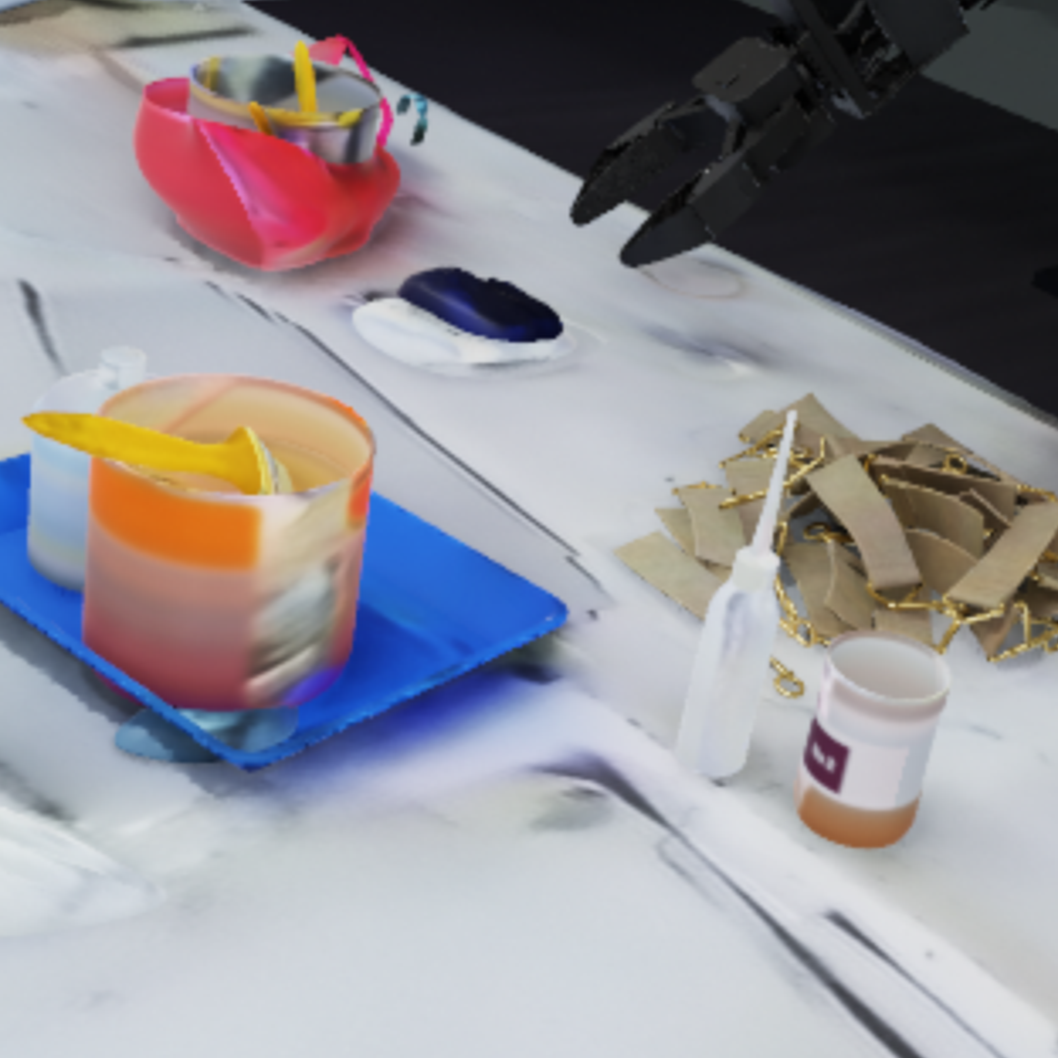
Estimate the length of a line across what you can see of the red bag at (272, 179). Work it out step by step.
Actual span ≈ 19.7 cm
Endpoints: (139, 165), (396, 192)
Apparent span = √((396 - 139)² + (192 - 165)²) = 258 px
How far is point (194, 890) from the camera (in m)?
0.82
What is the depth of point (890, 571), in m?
1.14
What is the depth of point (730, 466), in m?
1.27
